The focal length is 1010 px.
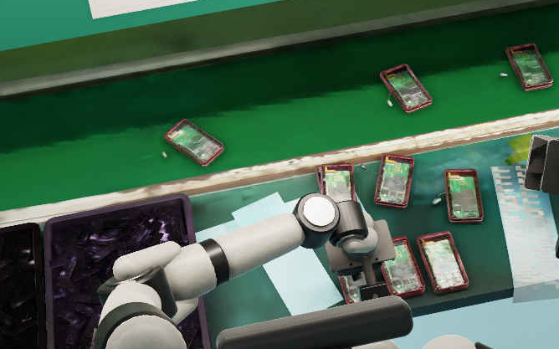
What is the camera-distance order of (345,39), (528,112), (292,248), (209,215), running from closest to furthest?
(292,248) < (209,215) < (528,112) < (345,39)

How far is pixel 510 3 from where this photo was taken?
2.035 meters

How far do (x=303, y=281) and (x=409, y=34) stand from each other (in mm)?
618

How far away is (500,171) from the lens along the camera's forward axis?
1786 mm

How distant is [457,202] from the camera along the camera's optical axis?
5.706 ft

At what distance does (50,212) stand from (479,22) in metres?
0.925

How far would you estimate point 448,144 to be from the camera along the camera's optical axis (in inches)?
72.17

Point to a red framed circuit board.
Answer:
(395, 189)

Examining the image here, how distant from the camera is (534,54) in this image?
195.8cm

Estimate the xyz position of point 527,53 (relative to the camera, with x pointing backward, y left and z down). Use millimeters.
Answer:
(-1962, -480, -235)

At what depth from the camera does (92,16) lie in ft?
4.547

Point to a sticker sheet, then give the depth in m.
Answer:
(541, 237), 1.701 m

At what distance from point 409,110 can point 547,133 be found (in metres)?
0.252

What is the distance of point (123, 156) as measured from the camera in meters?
1.868

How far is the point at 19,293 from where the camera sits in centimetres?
164.2

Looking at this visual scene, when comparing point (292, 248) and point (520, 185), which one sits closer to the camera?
point (292, 248)

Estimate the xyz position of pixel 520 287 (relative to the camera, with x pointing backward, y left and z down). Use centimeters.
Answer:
(-164.7, -39.2, 18.3)

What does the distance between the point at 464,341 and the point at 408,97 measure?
815 millimetres

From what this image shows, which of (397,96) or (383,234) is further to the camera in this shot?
(397,96)
